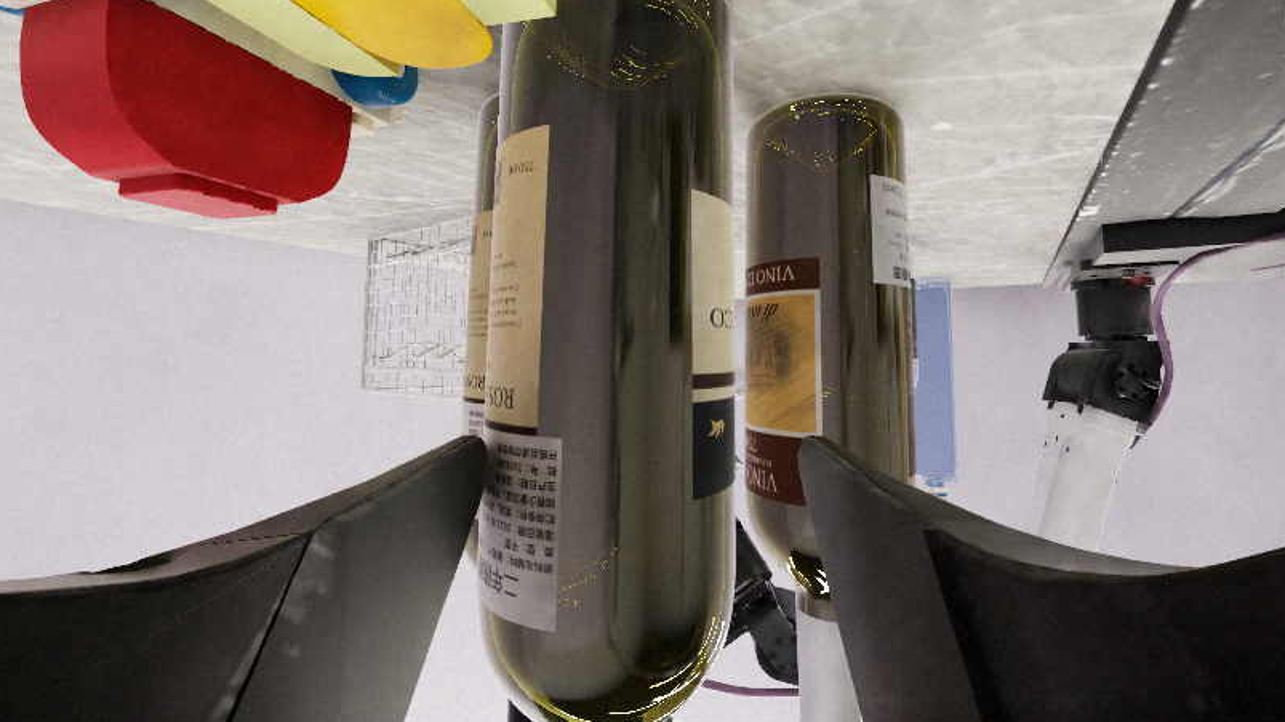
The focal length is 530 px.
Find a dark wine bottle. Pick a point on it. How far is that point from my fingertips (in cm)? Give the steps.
Where the fingertips would meet: at (640, 430), depth ~ 13.8 cm
Dark wine bottle: at (640, 160), depth ~ 13.5 cm
Ahead = object depth - fingertip depth = 13.5 - 13.8 = -0.3 cm
Right of the fingertips ~ 0.0 cm
Down from the fingertips ~ -6.9 cm
Straight-line distance = sqrt(ahead**2 + right**2 + down**2) = sqrt((-0.3)**2 + 0.0**2 + (-6.9)**2) = 6.9 cm
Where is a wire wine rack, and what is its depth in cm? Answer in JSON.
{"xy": [365, 381], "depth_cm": 50.6}
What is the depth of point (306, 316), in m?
0.591
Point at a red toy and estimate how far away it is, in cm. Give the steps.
Position in the image: (224, 149)
Edges: (128, 198), (212, 35)
Size in the image = sqrt((212 - 128)**2 + (198 - 35)**2) = 183 px
Actual size ~ 4.9 cm
Depth = focal length * actual size / size in the image = 530 * 4.9 / 183 = 14.2 cm
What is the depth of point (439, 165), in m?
0.324
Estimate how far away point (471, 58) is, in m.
0.147
